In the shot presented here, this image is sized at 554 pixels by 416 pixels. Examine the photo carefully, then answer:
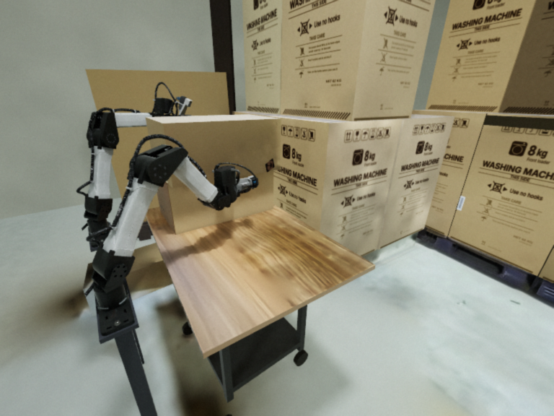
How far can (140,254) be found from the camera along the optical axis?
1827mm

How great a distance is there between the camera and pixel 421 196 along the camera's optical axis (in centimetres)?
214.1

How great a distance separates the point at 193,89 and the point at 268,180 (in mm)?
1483

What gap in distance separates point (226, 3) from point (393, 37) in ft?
4.668

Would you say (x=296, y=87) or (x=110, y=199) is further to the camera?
(x=296, y=87)

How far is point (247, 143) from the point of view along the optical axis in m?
1.030

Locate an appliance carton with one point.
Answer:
(260, 41)

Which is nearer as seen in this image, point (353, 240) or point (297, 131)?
point (297, 131)

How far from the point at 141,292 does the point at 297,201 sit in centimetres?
123.8

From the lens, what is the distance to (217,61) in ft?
7.785

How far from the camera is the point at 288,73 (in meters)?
1.757

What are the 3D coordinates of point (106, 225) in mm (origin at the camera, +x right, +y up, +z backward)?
(-672, -70, -994)

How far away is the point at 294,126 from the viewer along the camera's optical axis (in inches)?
60.82

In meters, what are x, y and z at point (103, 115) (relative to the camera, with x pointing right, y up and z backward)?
(-0.633, 0.338, -0.920)

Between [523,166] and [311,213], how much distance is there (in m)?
1.501

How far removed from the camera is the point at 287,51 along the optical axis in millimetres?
1722

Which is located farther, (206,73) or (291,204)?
(206,73)

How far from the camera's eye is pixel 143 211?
0.650 meters
